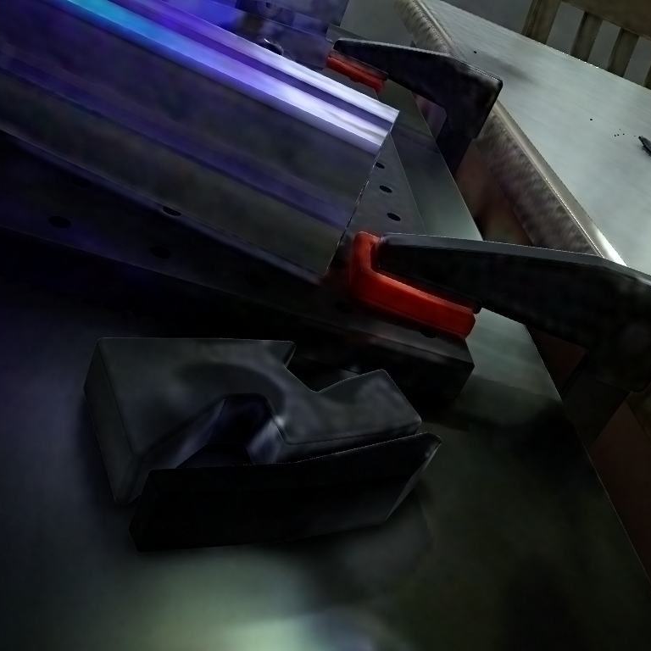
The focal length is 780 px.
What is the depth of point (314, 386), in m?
0.20
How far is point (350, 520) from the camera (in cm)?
15.6
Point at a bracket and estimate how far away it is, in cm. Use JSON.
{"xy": [313, 486], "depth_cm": 14.3}
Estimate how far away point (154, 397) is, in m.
0.15
